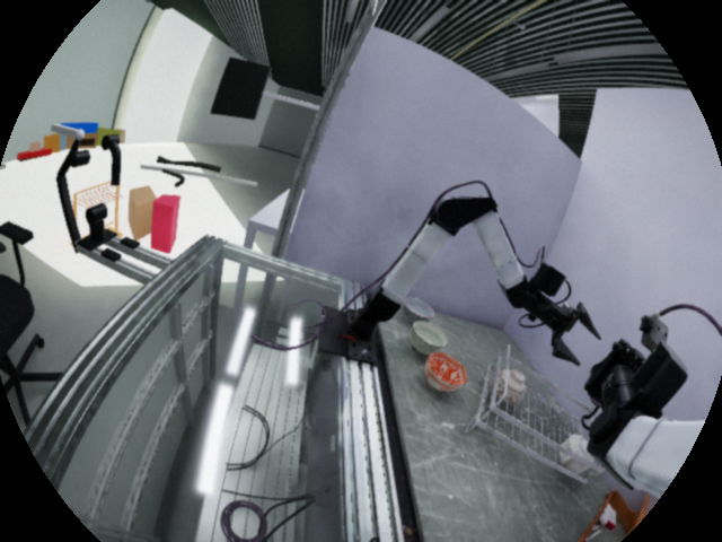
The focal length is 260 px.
real distance the white wire dish rack at pixel (512, 360) to the green patterned bowl at pixel (431, 338): 10.2 inches
the orange patterned bowl at pixel (436, 372) depth from viewpoint: 24.3 inches
depth offset the green patterned bowl at pixel (431, 338) relative to the spot at (436, 227): 9.2 inches
the spot at (508, 260) camera range: 19.6 inches
the white wire dish rack at pixel (512, 360) distance from lens: 24.6 inches
Distance (the spot at (508, 260), the orange patterned bowl at pixel (436, 372)): 13.1 inches
